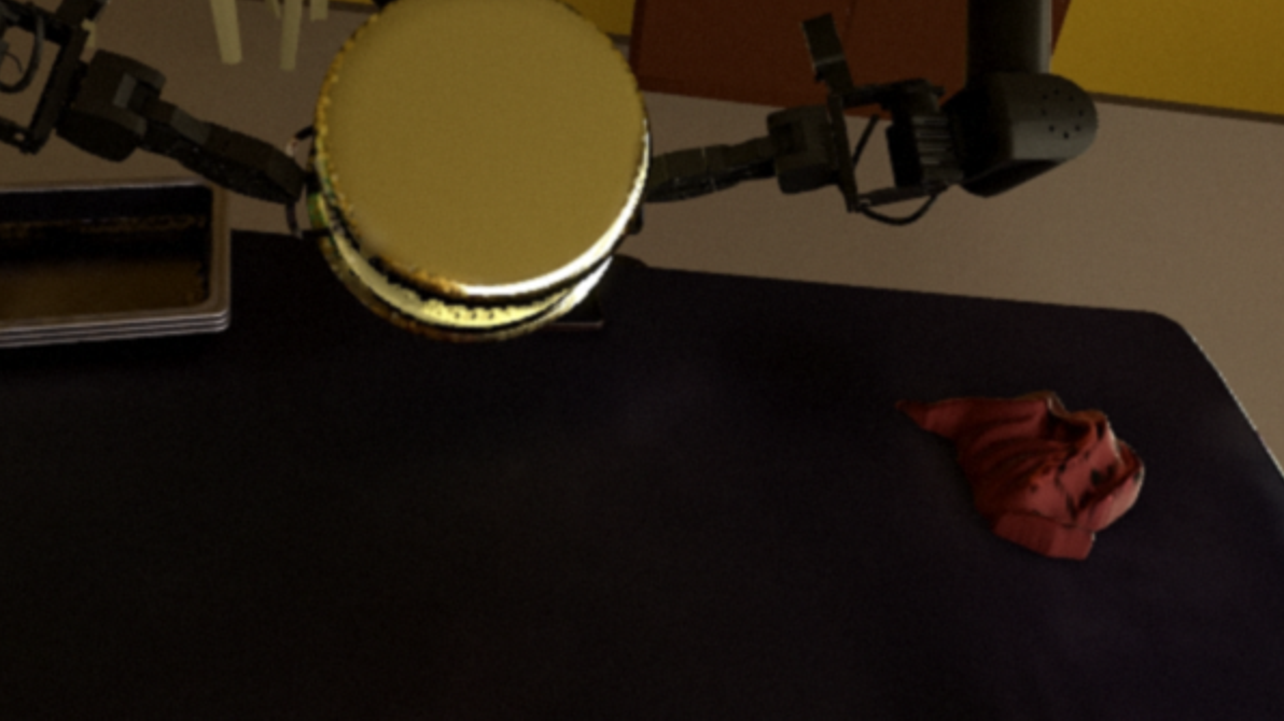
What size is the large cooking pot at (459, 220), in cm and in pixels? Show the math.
Real size ≈ 24.7 cm
Edge pixels: (340, 49), (605, 268)
Size in the image = sqrt((605 - 340)^2 + (268 - 49)^2) = 344 px
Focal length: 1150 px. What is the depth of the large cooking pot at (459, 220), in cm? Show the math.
Distance from the camera = focal length * real size / size in the image = 1150 * 24.7 / 344 = 82.6 cm
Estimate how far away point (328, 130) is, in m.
0.81
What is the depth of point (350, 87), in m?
0.82
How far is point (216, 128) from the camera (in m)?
0.92
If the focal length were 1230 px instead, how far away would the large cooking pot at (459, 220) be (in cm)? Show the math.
Distance from the camera = focal length * real size / size in the image = 1230 * 24.7 / 344 = 88.3 cm
